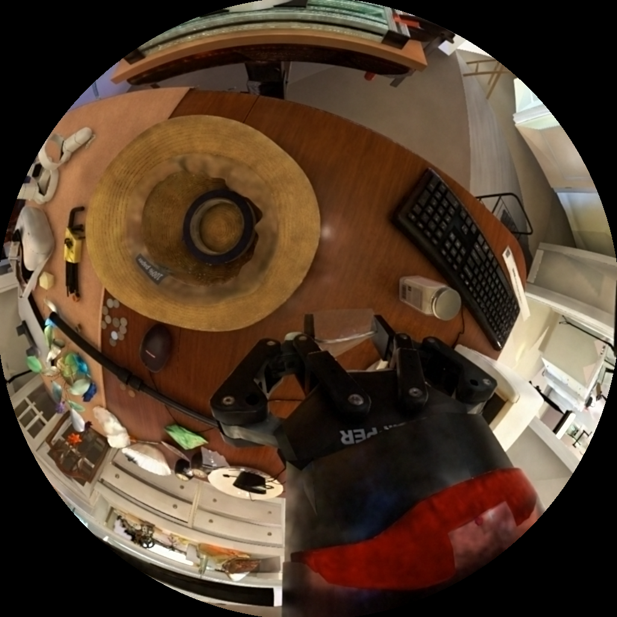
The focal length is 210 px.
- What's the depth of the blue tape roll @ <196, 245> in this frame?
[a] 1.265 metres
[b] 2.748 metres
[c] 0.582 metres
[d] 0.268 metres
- [d]
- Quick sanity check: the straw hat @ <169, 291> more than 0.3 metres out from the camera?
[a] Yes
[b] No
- [b]
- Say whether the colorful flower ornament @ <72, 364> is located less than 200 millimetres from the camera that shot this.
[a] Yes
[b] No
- [b]
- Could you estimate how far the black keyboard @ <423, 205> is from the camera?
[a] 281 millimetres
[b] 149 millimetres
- [a]
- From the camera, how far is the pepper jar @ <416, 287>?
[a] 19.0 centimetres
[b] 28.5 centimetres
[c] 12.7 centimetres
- [b]
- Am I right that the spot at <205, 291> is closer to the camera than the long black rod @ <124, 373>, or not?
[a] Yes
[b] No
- [a]
